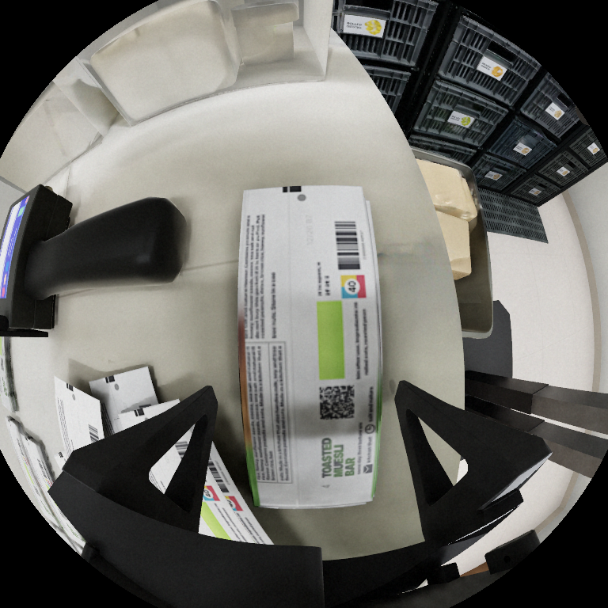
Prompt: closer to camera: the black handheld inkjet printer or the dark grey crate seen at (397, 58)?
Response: The black handheld inkjet printer.

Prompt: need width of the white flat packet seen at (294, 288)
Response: 77 millimeters.

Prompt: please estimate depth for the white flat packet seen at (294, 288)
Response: 128 millimeters.

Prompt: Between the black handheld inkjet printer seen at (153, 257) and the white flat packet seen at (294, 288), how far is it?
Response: 83 millimeters.

